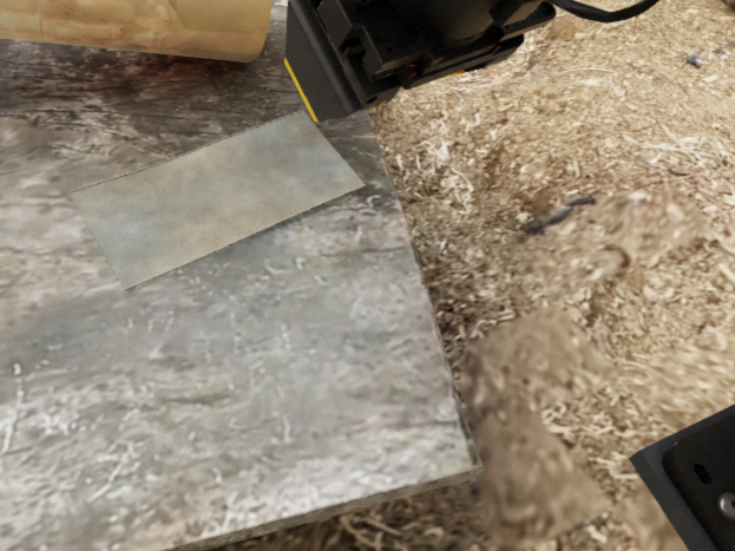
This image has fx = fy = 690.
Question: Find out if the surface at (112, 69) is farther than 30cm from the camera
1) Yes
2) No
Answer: 1)

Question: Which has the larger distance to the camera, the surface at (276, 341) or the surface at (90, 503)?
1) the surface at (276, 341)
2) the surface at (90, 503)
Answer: 1)

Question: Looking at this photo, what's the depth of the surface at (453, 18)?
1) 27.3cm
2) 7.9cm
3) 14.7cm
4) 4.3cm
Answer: 1)

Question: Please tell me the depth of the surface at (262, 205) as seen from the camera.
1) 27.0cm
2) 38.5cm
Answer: 2)

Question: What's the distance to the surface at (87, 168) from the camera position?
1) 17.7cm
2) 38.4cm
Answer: 2)

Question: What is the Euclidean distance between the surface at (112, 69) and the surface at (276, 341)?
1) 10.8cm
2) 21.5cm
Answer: 2)

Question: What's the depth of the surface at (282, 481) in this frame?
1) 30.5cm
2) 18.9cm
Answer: 1)

